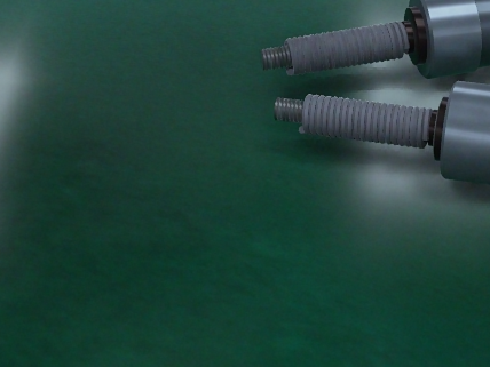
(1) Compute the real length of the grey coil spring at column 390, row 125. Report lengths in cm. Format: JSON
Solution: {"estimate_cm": 4.2}
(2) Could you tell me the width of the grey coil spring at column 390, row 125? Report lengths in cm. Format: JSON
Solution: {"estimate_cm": 1.4}
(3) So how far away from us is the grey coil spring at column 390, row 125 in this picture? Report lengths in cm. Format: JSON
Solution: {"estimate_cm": 38.9}
